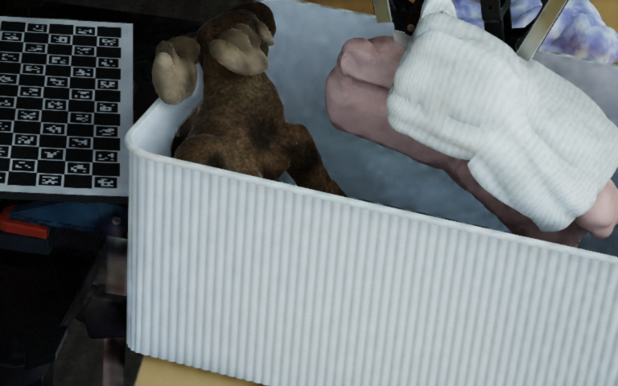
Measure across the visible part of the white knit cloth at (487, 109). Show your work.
Actual size ≈ 15.9 cm
Opposite edges: (404, 51), (602, 189)
Apparent size = √((602 − 404)² + (189 − 51)²) = 241 px
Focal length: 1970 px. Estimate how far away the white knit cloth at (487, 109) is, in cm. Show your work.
Distance = focal length × actual size ÷ apparent size = 1970 × 15.9 ÷ 241 = 130.0 cm
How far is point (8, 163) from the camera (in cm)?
143.2
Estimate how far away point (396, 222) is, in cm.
123.4
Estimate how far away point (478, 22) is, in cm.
181.5
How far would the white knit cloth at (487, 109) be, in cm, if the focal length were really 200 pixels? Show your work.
Distance = focal length × actual size ÷ apparent size = 200 × 15.9 ÷ 241 = 13.2 cm
